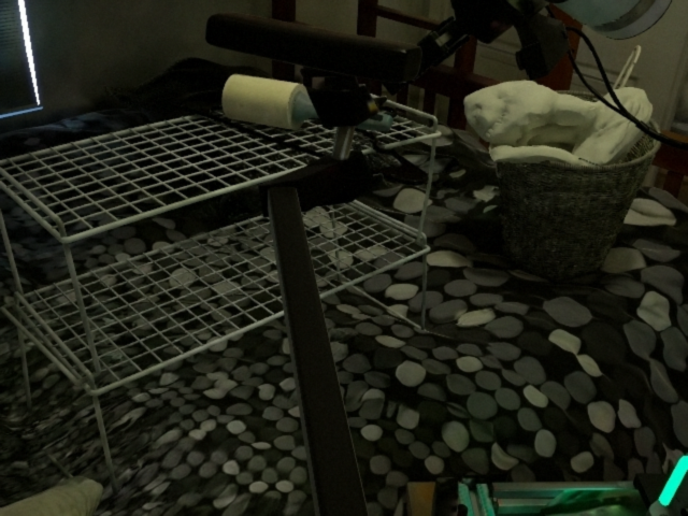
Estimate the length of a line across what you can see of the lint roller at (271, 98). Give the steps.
Actual span ~ 6.0 cm
Opposite edges: (267, 124), (275, 79)
Span in pixels = sqrt((275 - 267)**2 + (124 - 79)**2) = 46 px
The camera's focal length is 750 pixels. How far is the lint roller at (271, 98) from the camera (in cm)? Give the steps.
Depth = focal length * actual span / span in pixels = 750 * 6.0 / 46 = 97.8 cm
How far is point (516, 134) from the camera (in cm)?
123.2
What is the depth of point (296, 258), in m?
0.496
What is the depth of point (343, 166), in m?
0.622
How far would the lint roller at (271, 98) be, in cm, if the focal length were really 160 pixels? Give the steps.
Depth = focal length * actual span / span in pixels = 160 * 6.0 / 46 = 20.9 cm
